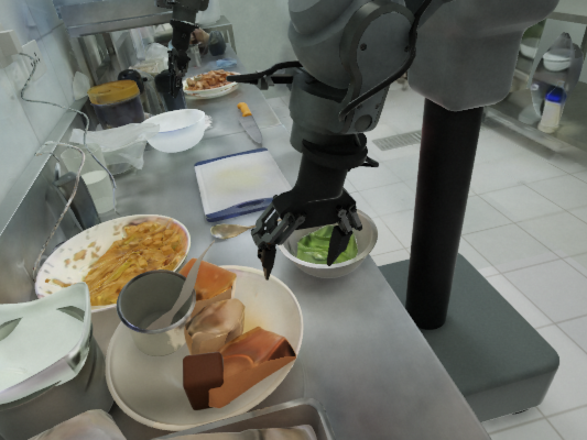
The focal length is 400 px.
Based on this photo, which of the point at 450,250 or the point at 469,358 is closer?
the point at 450,250

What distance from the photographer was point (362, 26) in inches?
11.11

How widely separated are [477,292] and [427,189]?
58.3 centimetres

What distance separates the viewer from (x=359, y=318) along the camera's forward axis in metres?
0.590

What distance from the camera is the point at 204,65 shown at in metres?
2.029

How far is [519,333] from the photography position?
126.9 cm

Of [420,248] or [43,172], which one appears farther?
[420,248]

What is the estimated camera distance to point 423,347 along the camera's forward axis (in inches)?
21.30

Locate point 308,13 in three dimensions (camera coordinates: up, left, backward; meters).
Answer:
(0.153, -0.011, -0.299)

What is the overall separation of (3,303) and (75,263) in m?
0.169

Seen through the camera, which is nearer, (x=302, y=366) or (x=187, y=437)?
(x=187, y=437)

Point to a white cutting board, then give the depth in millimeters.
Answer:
[260,180], 939 millimeters

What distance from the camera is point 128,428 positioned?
47.8 centimetres

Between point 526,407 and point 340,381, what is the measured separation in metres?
1.064

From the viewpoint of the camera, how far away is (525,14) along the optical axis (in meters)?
0.724

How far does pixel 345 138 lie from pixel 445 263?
88.8cm

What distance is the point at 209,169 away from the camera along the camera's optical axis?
39.88 inches

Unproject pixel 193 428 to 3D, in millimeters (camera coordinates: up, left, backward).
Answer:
(-216, 104, -411)

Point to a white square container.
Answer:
(6, 371)
